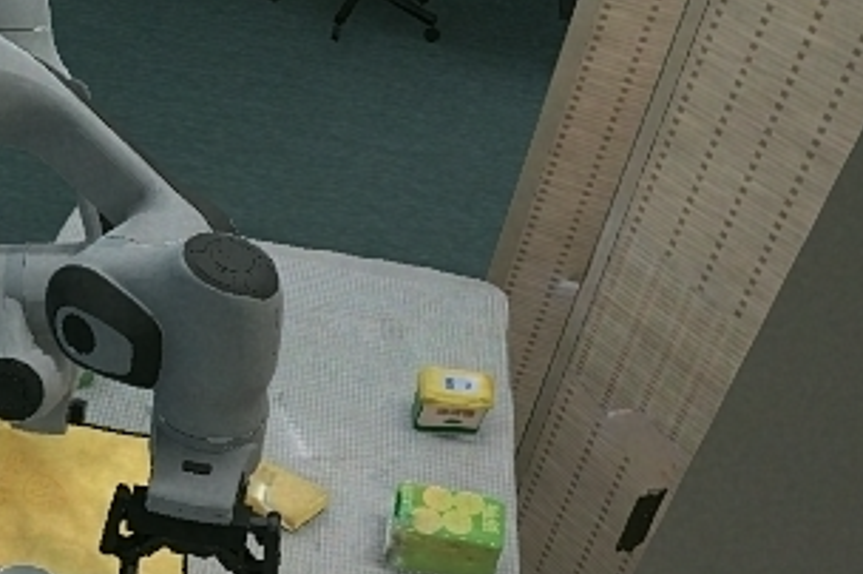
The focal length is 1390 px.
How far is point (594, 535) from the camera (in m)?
2.190
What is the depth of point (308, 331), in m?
2.021
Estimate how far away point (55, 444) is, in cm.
172.2
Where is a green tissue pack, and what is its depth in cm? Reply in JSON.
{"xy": [415, 521], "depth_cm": 162.4}
